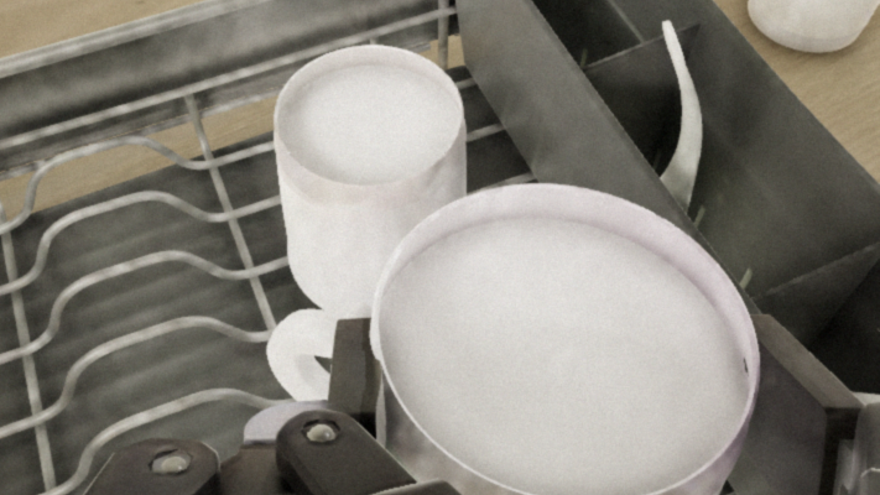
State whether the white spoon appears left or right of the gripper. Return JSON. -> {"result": "right"}
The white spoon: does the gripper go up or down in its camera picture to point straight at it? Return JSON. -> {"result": "up"}
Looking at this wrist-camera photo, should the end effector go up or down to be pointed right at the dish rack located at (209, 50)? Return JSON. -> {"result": "up"}
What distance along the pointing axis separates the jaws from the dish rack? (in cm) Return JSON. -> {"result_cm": 22.9}
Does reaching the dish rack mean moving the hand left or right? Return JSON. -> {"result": "left"}
